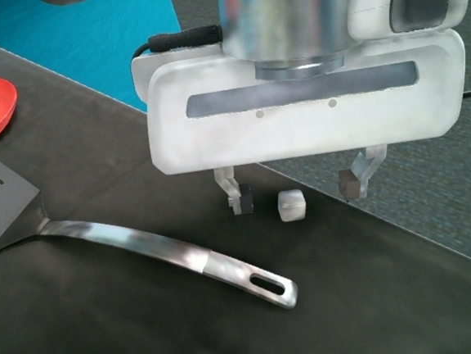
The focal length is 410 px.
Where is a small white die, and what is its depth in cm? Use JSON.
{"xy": [286, 203], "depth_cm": 30.8}
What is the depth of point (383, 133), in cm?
26.6
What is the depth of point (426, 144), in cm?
115.4
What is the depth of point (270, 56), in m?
0.225
